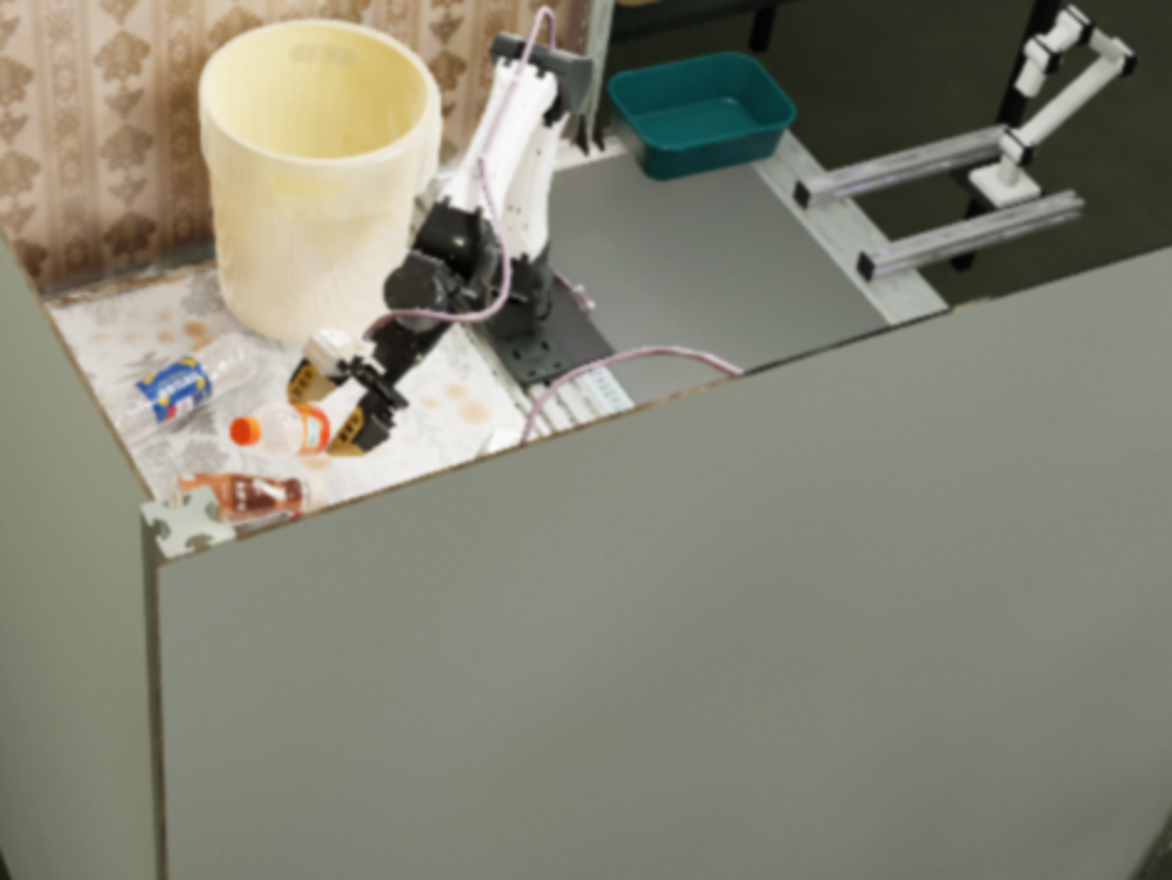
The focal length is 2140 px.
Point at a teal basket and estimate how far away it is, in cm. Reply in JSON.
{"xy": [695, 130], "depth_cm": 294.0}
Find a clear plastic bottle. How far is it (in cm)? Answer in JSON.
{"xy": [283, 422], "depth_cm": 216.5}
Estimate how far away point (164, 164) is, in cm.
261.5
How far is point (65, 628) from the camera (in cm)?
145.8
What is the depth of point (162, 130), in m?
2.576
